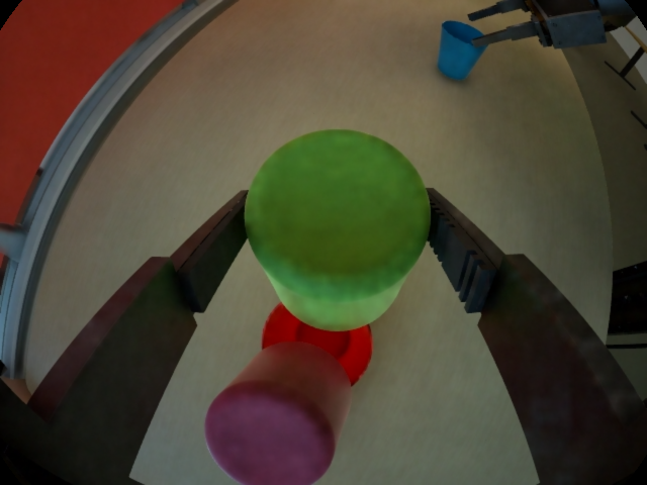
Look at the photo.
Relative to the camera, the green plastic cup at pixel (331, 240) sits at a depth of 0.069 m.
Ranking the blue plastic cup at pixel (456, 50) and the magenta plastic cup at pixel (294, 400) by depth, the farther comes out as the blue plastic cup.
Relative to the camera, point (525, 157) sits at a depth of 0.296 m.
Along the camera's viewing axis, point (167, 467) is 0.207 m out.
